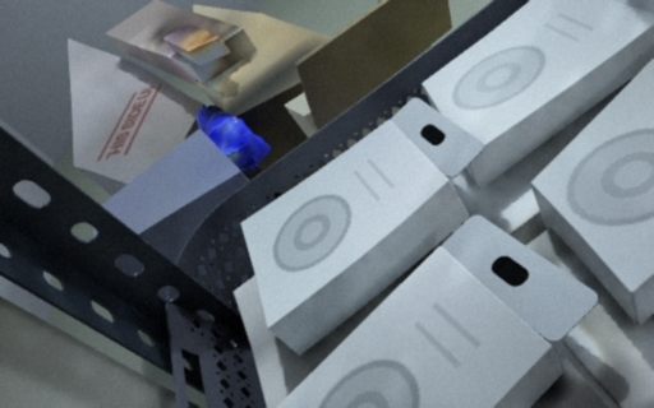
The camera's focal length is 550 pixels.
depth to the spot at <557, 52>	29.1 centimeters
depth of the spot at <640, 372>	19.8 centimeters
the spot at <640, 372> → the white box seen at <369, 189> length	14.5 centimeters
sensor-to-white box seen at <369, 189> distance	28.7 centimeters
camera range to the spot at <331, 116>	50.4 centimeters
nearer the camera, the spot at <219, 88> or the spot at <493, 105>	the spot at <493, 105>
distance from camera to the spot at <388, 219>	26.8 centimeters
